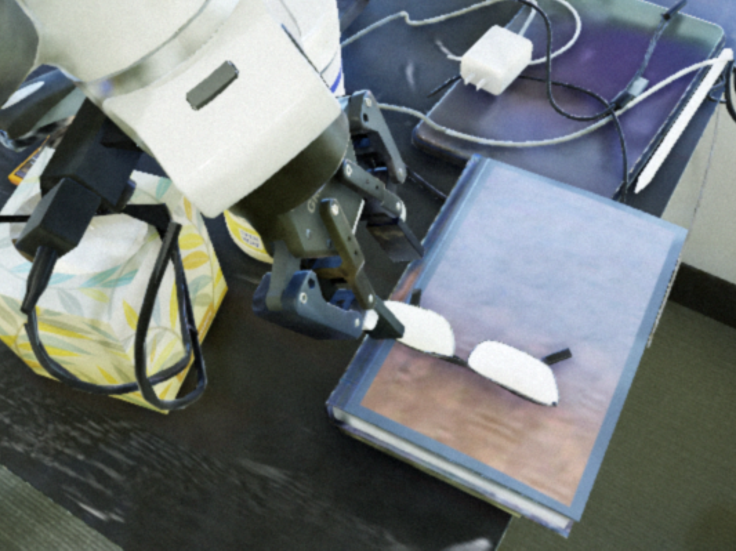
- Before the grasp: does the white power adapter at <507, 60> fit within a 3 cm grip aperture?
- no
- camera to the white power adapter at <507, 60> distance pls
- 67.9 cm
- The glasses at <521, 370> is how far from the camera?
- 49.2 cm
